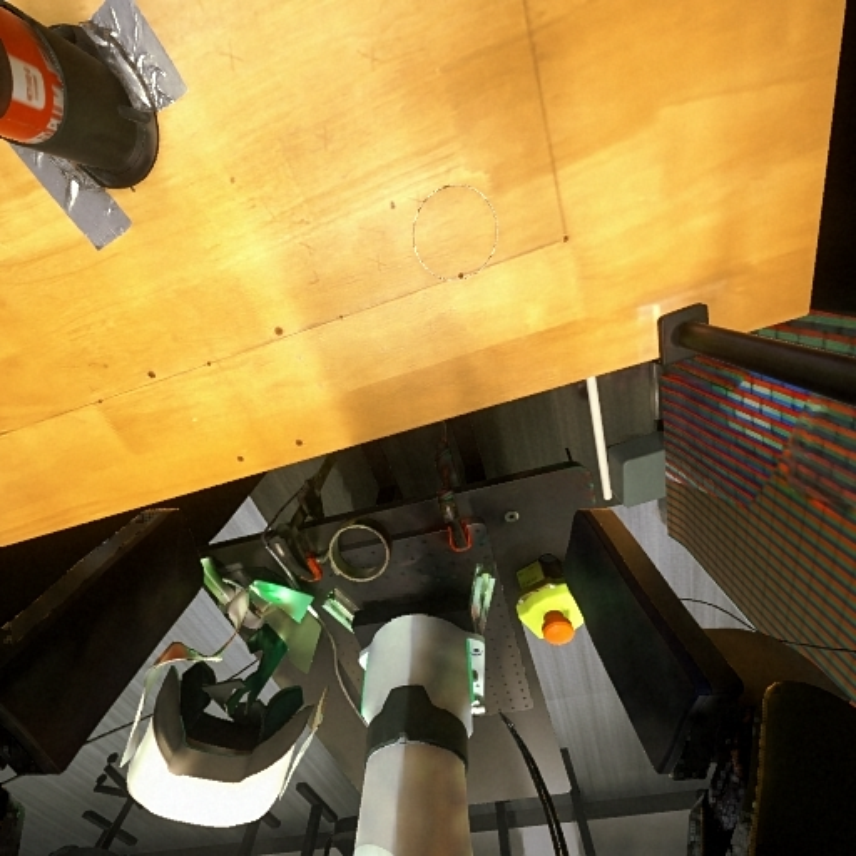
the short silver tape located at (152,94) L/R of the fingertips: Left.
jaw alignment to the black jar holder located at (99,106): 23.4cm left, then 17.1cm up.
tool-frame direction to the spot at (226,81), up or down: Up.
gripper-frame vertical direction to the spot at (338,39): Up.
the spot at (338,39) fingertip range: 37.8cm.
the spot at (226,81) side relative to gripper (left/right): Left.
